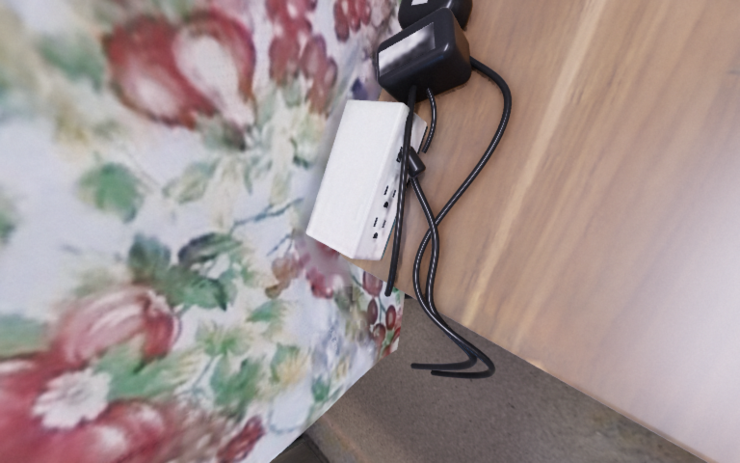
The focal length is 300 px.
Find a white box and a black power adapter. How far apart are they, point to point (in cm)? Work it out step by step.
White box: pixel (370, 136), depth ≈ 26.6 cm
Black power adapter: pixel (411, 63), depth ≈ 24.5 cm
Gap in the image plane ≈ 6.3 cm
Depth gap = 26.6 − 24.5 = 2.1 cm
Straight-line distance = √(gap in the image plane² + depth gap²) = √(6.3² + 2.1²) = 6.6 cm
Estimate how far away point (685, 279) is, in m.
0.173
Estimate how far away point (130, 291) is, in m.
0.206
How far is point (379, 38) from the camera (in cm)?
30.6
